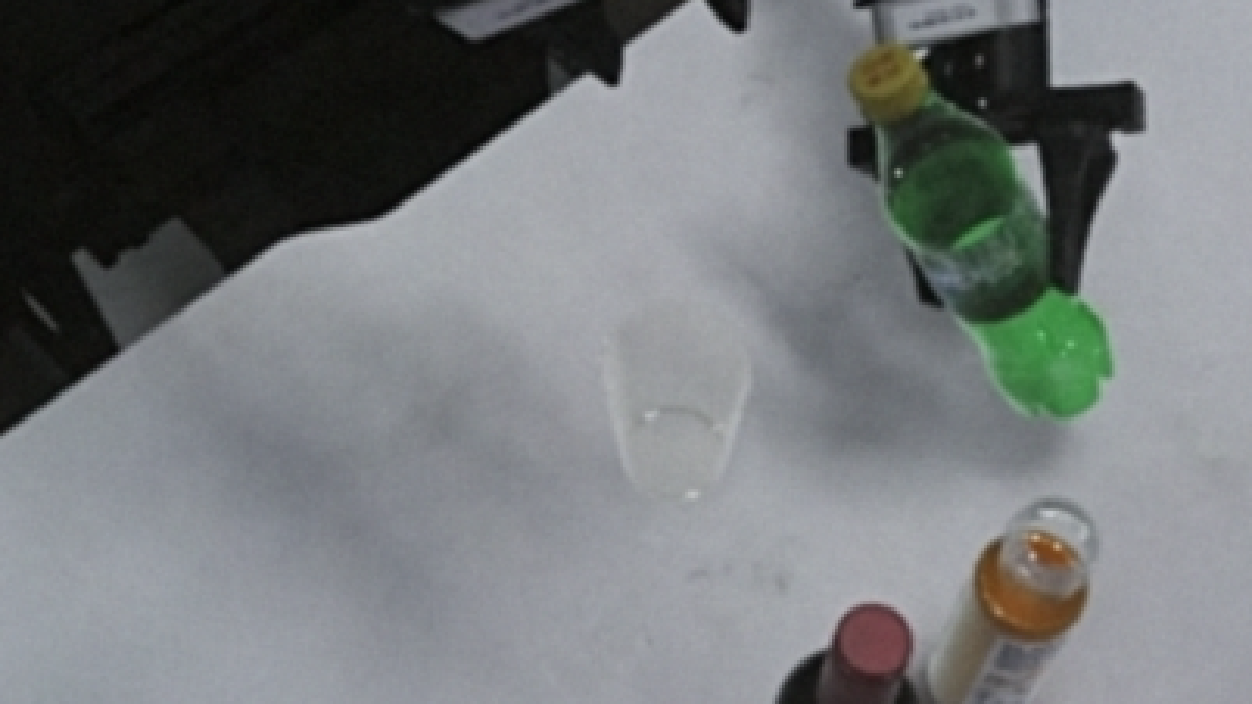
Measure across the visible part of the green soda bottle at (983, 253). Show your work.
True span ≈ 6.1 cm
Edges: (931, 286), (1046, 215)
Span in pixels = √((1046 - 931)² + (286 - 215)²) = 135 px
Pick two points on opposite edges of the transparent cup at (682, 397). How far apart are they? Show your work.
True span ≈ 7.2 cm
Edges: (611, 417), (756, 377)
Span in pixels = √((756 - 611)² + (417 - 377)²) = 150 px
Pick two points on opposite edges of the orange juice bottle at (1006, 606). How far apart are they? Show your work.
True span ≈ 5.1 cm
Edges: (965, 581), (1065, 641)
Span in pixels = √((1065 - 965)² + (641 - 581)²) = 117 px
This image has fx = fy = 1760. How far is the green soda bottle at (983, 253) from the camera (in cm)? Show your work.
Depth = focal length · true span / span in pixels = 1760 · 6.1 / 135 = 79.5 cm
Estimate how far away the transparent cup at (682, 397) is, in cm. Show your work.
Depth = focal length · true span / span in pixels = 1760 · 7.2 / 150 = 84.5 cm
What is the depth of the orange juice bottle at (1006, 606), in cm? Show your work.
Depth = focal length · true span / span in pixels = 1760 · 5.1 / 117 = 76.7 cm
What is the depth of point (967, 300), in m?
0.81
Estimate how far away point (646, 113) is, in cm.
102.1
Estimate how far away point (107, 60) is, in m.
1.02
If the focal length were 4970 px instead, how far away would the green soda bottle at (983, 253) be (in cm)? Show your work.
Depth = focal length · true span / span in pixels = 4970 · 6.1 / 135 = 224.6 cm
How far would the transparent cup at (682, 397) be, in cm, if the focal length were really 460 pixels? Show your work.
Depth = focal length · true span / span in pixels = 460 · 7.2 / 150 = 22.1 cm
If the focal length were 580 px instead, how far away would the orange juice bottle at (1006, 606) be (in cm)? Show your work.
Depth = focal length · true span / span in pixels = 580 · 5.1 / 117 = 25.3 cm
